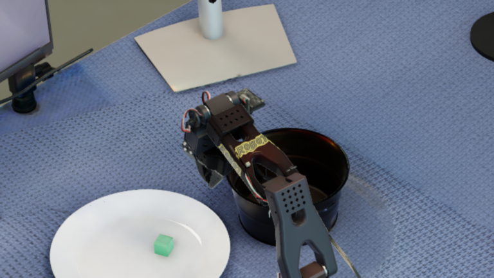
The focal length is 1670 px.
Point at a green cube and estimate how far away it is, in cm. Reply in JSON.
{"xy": [166, 245], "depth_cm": 226.6}
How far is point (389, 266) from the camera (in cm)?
225.7
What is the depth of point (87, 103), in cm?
254.9
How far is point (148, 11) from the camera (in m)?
3.997
